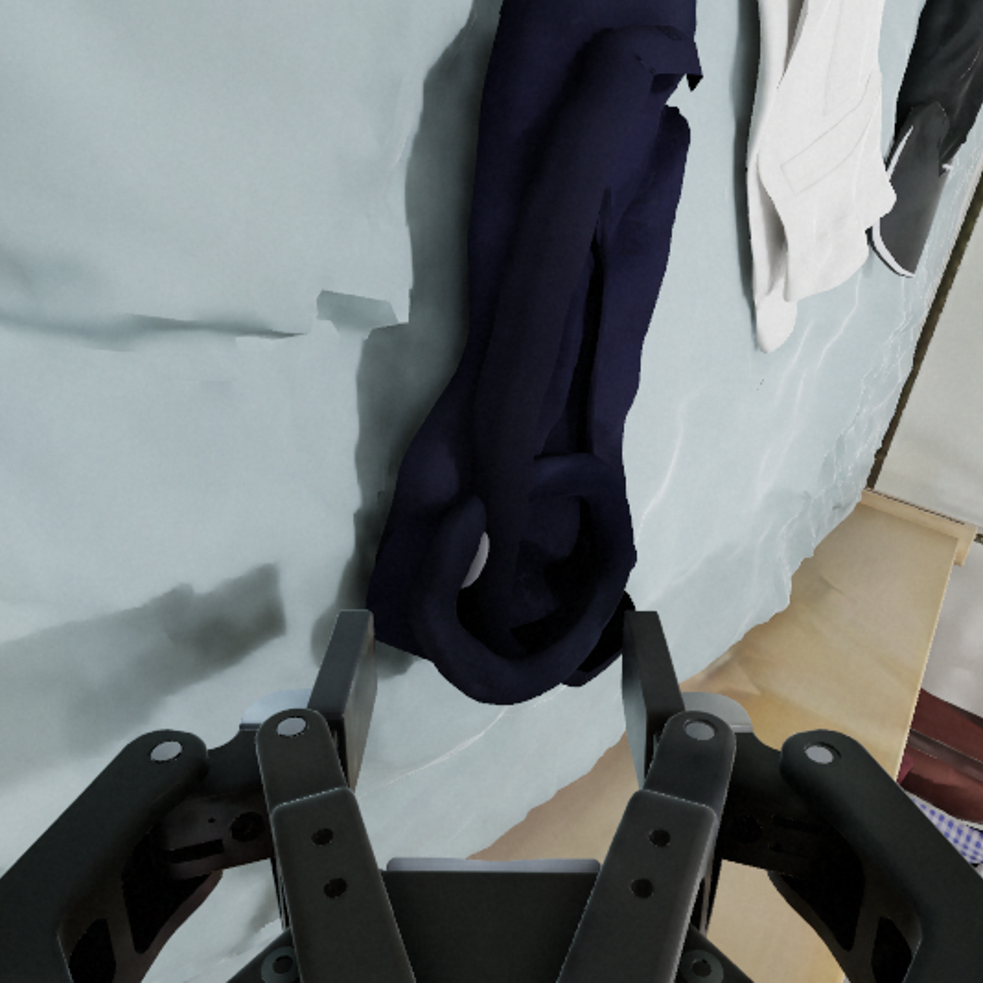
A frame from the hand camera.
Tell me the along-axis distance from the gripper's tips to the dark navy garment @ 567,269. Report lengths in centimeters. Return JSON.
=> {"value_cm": 5}
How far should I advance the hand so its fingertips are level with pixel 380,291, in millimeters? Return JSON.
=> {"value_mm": 51}
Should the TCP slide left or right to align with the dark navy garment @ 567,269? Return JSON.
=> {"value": "right"}
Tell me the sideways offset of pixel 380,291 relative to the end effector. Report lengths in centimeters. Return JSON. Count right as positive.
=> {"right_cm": -3}
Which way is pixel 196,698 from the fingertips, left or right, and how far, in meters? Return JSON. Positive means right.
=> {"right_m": -0.08}
